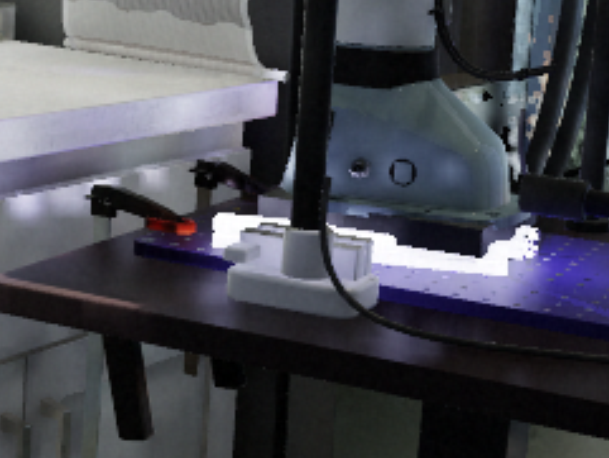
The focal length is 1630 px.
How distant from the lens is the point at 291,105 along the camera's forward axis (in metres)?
1.90

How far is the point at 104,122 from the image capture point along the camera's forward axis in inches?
63.43

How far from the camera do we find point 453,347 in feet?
3.93

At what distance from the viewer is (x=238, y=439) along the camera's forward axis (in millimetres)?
2018
